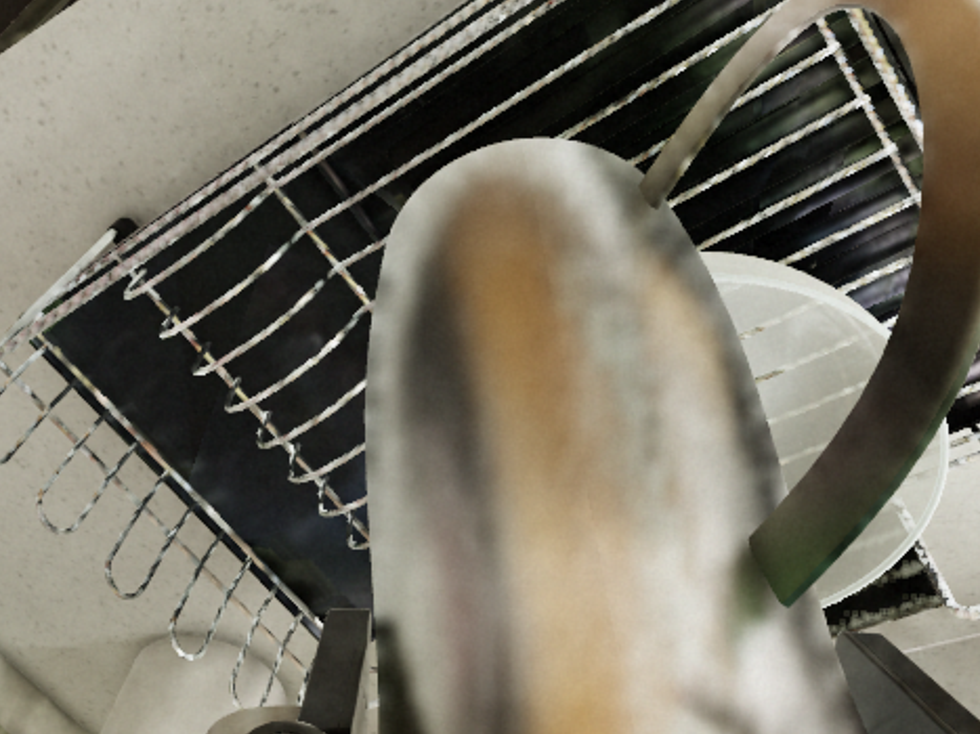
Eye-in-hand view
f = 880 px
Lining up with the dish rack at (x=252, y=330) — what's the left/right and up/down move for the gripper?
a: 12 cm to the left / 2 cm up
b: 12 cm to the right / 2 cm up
a
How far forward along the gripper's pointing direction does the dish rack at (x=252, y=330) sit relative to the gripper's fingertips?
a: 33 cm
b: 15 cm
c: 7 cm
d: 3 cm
a
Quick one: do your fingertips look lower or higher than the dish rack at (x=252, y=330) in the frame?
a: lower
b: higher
a
